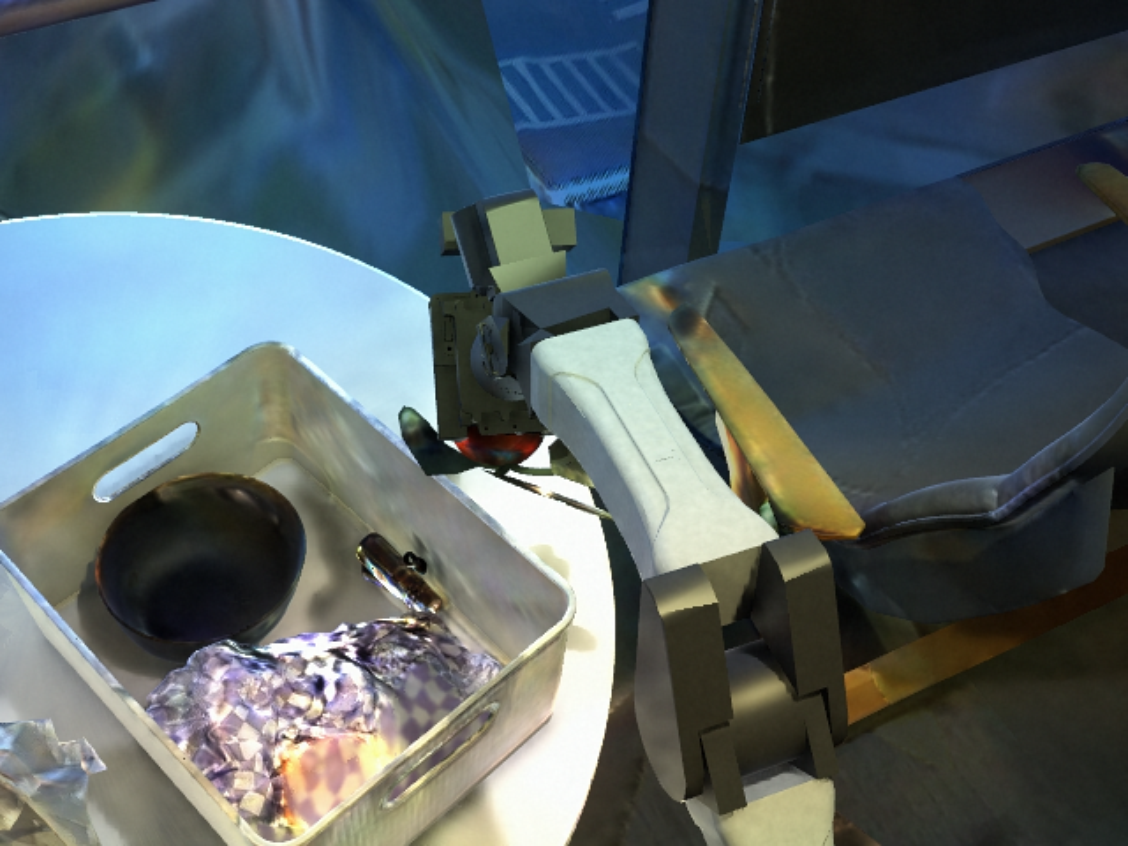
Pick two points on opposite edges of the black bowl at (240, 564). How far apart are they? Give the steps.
True size ~ 17.2 cm
Edge pixels: (98, 593), (306, 536)
Size in pixels = sqrt((306 - 98)**2 + (593 - 536)**2) = 216 px
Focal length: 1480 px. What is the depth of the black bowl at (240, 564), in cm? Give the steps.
Depth = focal length * true size / size in pixels = 1480 * 17.2 / 216 = 117.9 cm
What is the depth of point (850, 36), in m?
2.101
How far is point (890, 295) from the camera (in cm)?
207.3
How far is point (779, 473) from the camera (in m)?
1.628
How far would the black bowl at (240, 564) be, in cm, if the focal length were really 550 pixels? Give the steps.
Depth = focal length * true size / size in pixels = 550 * 17.2 / 216 = 43.8 cm
